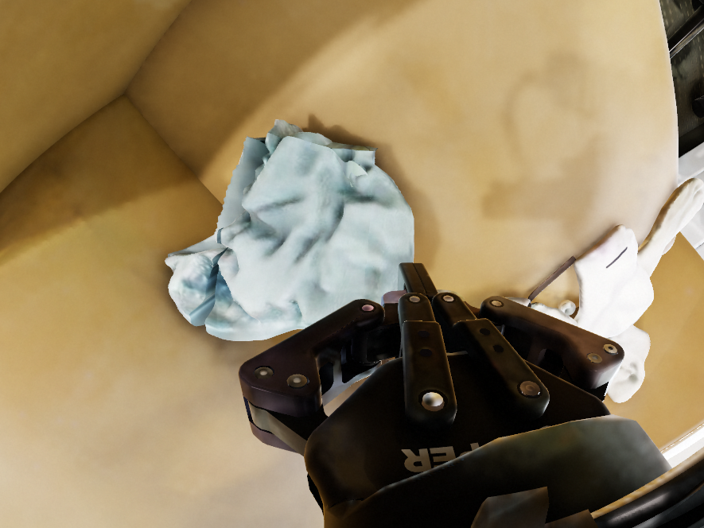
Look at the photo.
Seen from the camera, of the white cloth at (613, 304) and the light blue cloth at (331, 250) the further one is the white cloth.
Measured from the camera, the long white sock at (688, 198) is 26 centimeters away.
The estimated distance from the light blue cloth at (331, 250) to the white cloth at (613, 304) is 31 centimeters.
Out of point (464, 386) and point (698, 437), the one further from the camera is point (698, 437).
